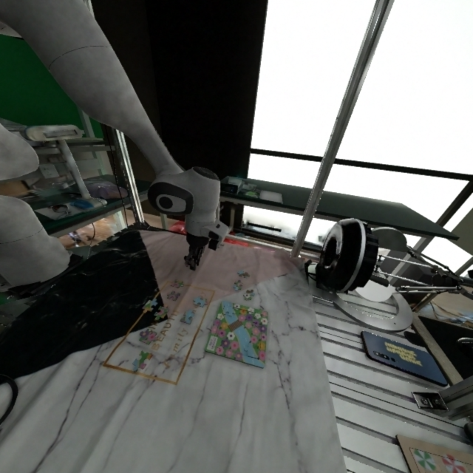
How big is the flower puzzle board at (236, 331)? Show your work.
Physical size ~ 14.8 cm
Opposite edges: (212, 325), (265, 340)
Size in the image = sqrt((265 - 212)**2 + (340 - 325)**2) = 55 px
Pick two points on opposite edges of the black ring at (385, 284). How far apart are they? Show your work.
Physical size ~ 27.2 cm
Opposite edges: (363, 325), (408, 246)
Size in the image = sqrt((408 - 363)**2 + (325 - 246)**2) = 91 px
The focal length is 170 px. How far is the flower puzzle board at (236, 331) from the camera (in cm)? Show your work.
Distance = focal length * physical size / size in the image = 170 * 14.8 / 55 = 45.7 cm
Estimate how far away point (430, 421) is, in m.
0.341
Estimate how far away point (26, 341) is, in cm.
39.5
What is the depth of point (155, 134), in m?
0.422
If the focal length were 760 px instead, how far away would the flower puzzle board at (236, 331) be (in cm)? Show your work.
Distance = focal length * physical size / size in the image = 760 * 14.8 / 55 = 204.5 cm
